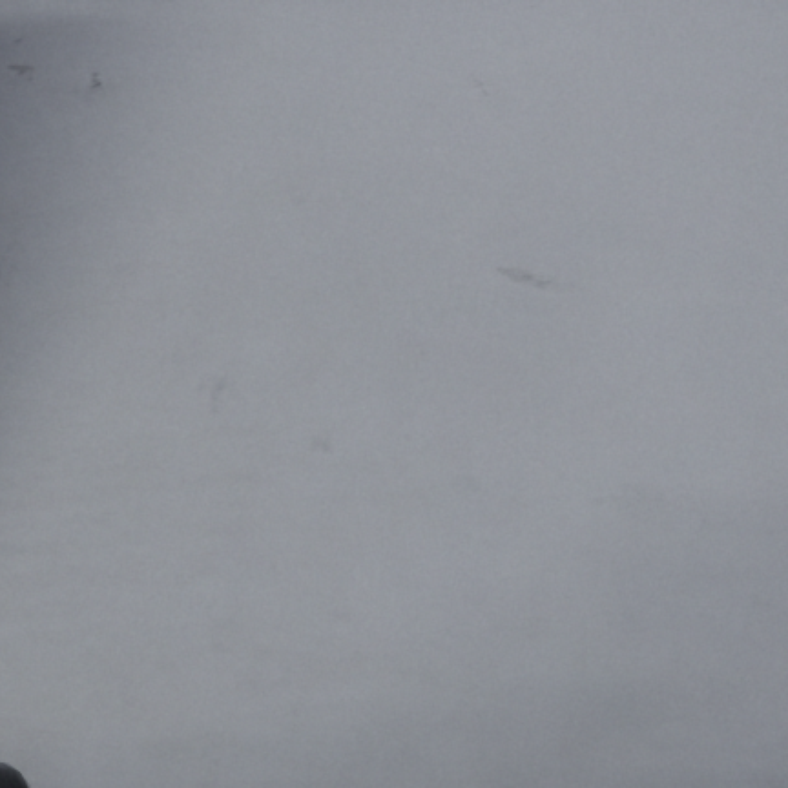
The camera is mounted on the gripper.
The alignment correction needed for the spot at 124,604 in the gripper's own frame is 0.05 meters to the left and 0.02 meters down.
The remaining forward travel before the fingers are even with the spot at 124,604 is 0.05 meters.
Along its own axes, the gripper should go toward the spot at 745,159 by 0.05 meters to the right and 0.01 meters up.
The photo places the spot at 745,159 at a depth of 0.23 meters.
